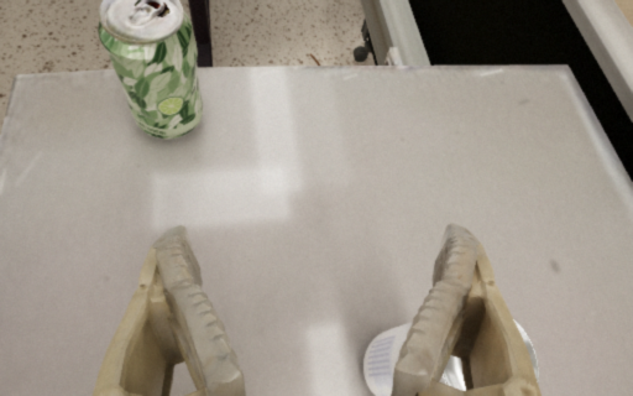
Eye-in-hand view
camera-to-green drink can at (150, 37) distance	25.3 centimetres
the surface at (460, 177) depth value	38.7 centimetres
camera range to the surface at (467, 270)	13.2 centimetres
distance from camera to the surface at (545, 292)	34.8 centimetres
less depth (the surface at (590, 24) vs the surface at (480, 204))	The surface at (480, 204)
